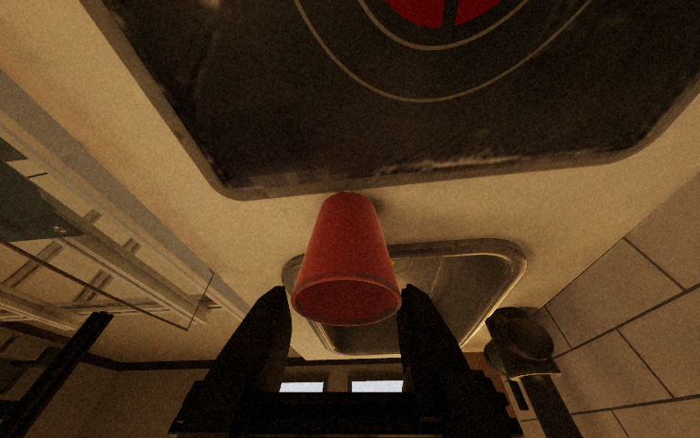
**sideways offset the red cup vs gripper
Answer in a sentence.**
The lateral offset of the red cup from the gripper fingertips is 6 mm to the left.

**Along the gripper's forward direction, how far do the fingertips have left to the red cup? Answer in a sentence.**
The forward offset of the red cup from the gripper's fingertips along the gripper's axis is 8 mm.

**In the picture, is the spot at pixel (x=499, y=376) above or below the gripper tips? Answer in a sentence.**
In the picture, the spot at pixel (x=499, y=376) is below the gripper tips.

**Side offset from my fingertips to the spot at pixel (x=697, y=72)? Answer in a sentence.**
The off-center distance of the spot at pixel (x=697, y=72) from the gripper centerline is 117 mm to the right.

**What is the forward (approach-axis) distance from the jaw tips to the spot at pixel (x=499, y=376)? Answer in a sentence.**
The axial distance from the jaws to the spot at pixel (x=499, y=376) is 66 mm.

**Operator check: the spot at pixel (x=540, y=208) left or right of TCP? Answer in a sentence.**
To reach the spot at pixel (x=540, y=208), the hand has to go right.

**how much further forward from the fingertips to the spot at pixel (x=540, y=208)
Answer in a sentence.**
The approach-axis offset between the TCP and the spot at pixel (x=540, y=208) is 37 mm.

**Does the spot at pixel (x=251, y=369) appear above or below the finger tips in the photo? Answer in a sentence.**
The spot at pixel (x=251, y=369) appears below the finger tips in the photo.

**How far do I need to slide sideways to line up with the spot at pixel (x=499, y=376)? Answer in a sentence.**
To line the gripper up with the spot at pixel (x=499, y=376), it needs to move 203 mm to the right.

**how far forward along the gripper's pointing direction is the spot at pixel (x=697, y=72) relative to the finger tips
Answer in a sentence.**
The fingertips would come level with the spot at pixel (x=697, y=72) after a forward move of 19 mm.

